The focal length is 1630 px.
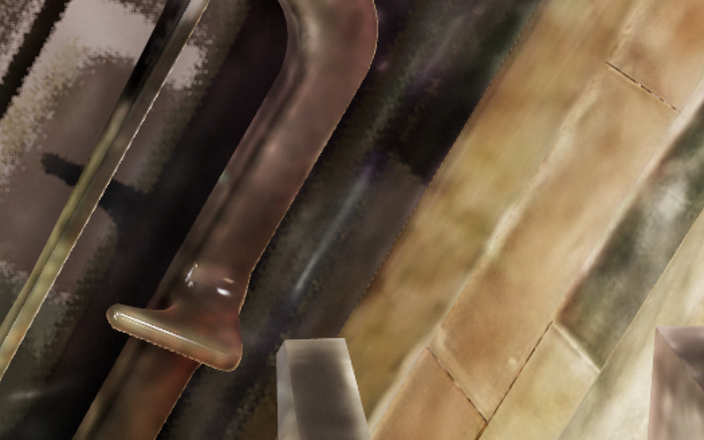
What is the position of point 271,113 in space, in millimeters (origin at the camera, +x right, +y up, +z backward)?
(-22, 29, -437)

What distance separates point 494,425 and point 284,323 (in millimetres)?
69

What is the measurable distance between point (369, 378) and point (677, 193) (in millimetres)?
122

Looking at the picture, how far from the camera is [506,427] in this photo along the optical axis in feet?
1.559

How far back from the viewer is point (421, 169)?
0.487 m

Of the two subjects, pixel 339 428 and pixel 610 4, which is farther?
pixel 610 4

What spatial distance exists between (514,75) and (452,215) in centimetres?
4.7

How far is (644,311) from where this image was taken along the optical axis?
356 millimetres

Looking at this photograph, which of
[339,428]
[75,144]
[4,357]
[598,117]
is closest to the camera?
[339,428]

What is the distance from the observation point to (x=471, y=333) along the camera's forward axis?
50.4cm

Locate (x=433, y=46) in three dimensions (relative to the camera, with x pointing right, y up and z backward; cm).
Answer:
(2.3, 5.0, -47.1)

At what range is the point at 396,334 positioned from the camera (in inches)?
20.27

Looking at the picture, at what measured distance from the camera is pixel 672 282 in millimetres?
351

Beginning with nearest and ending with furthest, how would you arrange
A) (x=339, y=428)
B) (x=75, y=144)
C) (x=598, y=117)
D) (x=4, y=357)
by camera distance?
(x=339, y=428)
(x=4, y=357)
(x=75, y=144)
(x=598, y=117)

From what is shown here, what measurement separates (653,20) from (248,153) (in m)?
0.132

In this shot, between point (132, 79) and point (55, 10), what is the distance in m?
0.050

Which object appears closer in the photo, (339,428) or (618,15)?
(339,428)

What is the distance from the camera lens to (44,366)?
0.472 metres

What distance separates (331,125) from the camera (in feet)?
1.441

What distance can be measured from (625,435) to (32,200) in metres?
0.185

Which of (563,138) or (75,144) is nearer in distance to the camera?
(75,144)

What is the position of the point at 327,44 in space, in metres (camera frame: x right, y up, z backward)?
(-0.006, 0.046, -0.430)

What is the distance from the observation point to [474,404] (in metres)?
0.491
